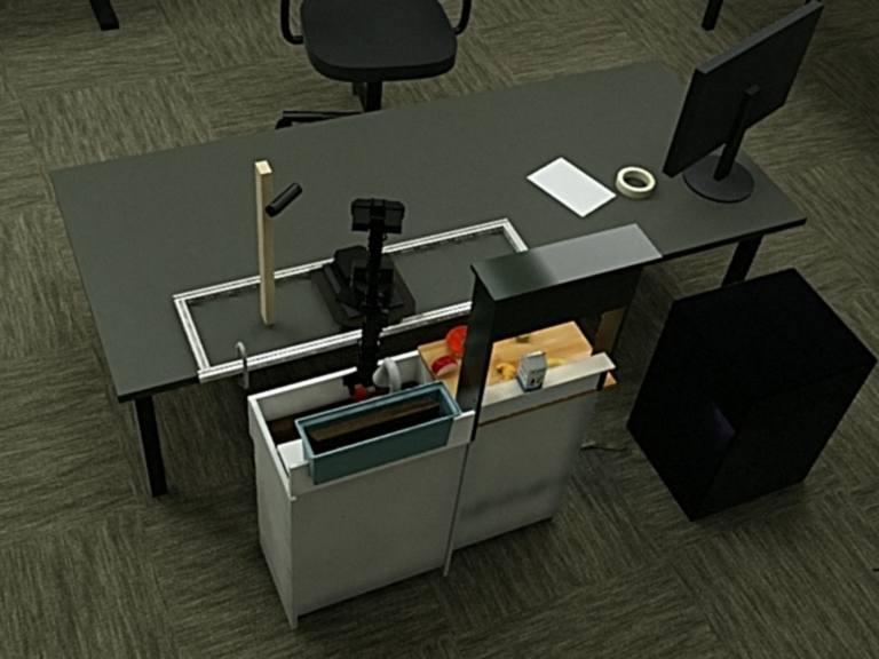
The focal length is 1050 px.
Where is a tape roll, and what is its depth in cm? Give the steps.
Pixel: (625, 189)
Endpoints: (616, 177), (652, 187)
Span in pixels = √((652 − 616)² + (187 − 177)²) = 37 px
Real span ≈ 9.8 cm
Distance = focal length × real span ÷ span in pixels = 1050 × 9.8 ÷ 37 = 278.1 cm
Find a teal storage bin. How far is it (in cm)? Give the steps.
Pixel: (367, 449)
Endpoints: (303, 453), (459, 409)
Span in pixels = √((459 − 303)² + (453 − 409)²) = 162 px
Real span ≈ 31.9 cm
Distance = focal length × real span ÷ span in pixels = 1050 × 31.9 ÷ 162 = 206.8 cm
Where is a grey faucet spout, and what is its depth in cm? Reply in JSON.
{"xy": [392, 378], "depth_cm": 204.6}
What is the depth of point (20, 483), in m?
2.671
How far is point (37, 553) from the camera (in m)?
2.546
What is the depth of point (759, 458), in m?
2.659
